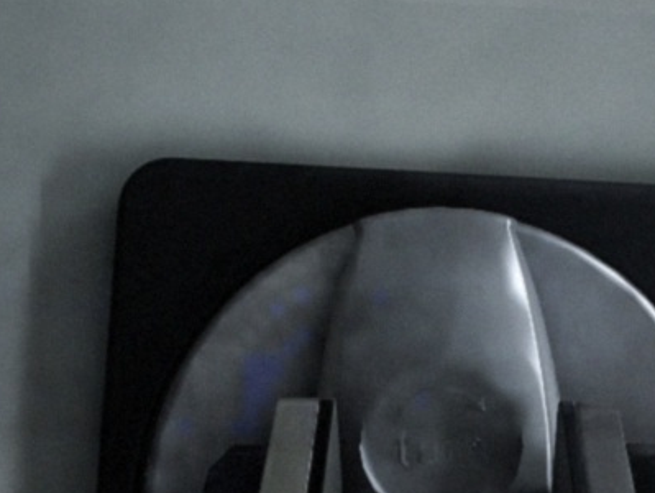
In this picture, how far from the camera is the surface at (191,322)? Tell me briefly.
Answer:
Depth: 0.168 meters.
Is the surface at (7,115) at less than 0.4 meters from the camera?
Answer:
yes
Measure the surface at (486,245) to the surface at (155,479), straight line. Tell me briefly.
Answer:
Roughly 0.051 meters in a straight line.
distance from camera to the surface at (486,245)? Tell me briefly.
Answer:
Somewhere near 0.162 meters.
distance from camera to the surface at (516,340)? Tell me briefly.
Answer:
About 0.156 meters.
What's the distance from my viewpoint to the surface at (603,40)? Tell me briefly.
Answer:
Maybe 0.174 meters.
